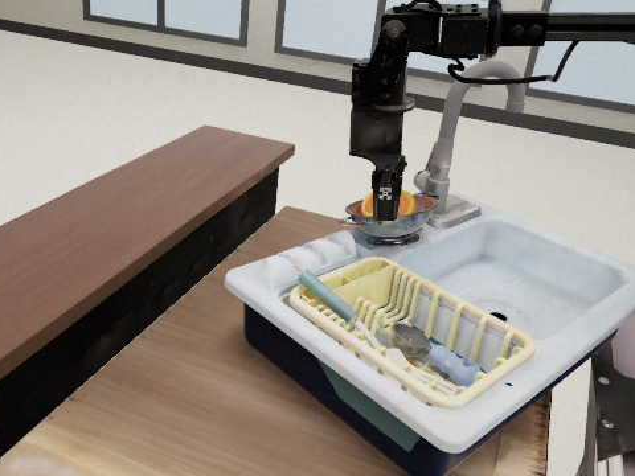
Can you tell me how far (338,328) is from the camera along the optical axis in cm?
51.5

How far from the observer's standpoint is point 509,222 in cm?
76.4

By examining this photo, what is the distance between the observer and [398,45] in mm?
511

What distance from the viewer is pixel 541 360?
0.519 metres

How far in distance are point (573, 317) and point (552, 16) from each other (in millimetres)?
347

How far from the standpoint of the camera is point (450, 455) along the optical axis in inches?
18.81

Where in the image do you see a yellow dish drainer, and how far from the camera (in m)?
(365, 288), 0.597 m

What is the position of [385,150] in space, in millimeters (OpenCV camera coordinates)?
(62, -80, 565)

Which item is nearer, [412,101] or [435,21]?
[435,21]

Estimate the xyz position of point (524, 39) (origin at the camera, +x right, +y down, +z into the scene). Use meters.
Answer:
(0.164, -0.158, 0.499)

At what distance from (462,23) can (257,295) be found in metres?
0.283

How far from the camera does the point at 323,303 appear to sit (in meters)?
0.560

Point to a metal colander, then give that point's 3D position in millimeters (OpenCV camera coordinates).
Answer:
(385, 229), at (71, -9, 649)

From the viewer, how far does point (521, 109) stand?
0.709 meters

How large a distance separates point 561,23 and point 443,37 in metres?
0.091

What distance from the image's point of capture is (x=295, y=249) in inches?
23.76

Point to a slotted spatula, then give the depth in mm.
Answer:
(339,303), 541 mm

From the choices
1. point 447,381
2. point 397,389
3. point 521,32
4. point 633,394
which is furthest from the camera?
point 633,394

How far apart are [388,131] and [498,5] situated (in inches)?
5.24

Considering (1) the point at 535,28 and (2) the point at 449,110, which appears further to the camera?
(2) the point at 449,110

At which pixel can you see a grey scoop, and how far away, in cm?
(413,340), 58.7 cm
